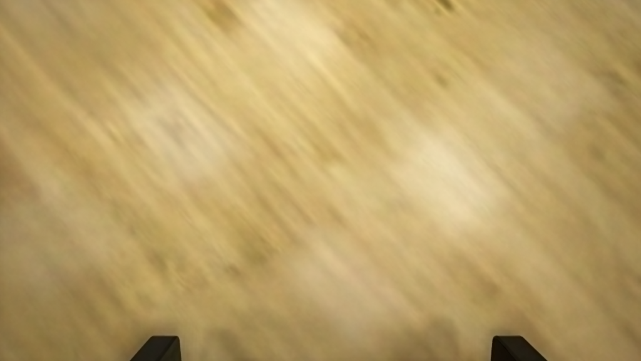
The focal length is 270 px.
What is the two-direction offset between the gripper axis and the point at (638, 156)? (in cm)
right: 11.3 cm and up: 5.8 cm

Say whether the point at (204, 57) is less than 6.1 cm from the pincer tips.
no

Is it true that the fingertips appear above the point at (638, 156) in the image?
no

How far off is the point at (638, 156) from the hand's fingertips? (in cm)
approx. 12.8 cm

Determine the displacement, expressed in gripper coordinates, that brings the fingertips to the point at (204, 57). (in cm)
left: 4.7 cm, up: 9.4 cm and forward: 2.2 cm

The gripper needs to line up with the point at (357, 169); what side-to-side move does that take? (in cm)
right: 0.9 cm

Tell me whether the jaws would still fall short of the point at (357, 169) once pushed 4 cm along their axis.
no

